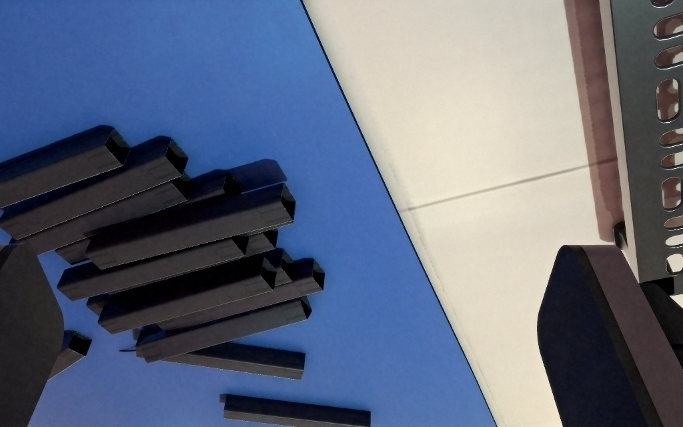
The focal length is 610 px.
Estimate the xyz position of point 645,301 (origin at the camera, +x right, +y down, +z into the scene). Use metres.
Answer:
(0.038, 0.011, 0.076)

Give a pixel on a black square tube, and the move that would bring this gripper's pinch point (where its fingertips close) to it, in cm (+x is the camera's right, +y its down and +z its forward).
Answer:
[210, 220], offset (-8.8, -0.4, 34.2)

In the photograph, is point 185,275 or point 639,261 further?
point 185,275

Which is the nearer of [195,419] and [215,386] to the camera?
[215,386]

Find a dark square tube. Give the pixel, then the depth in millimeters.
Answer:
(91, 223), 475 millimeters

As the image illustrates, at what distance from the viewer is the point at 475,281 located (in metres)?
0.546

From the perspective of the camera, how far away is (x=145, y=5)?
1.204 ft

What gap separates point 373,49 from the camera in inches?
15.24

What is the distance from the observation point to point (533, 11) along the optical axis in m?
0.364

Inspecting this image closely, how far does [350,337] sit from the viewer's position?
0.607 meters

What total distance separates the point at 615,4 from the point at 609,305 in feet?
0.894

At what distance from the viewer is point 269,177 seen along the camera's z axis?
46.1 centimetres

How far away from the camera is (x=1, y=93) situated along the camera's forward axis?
16.45 inches

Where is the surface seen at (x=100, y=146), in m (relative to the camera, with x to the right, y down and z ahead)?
(-0.167, -0.046, 0.420)

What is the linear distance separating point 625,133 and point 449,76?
113mm

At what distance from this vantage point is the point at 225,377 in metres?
0.676

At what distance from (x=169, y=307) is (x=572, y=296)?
47.0 centimetres

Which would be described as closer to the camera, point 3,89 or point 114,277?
point 3,89

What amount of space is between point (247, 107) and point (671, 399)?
0.377 metres
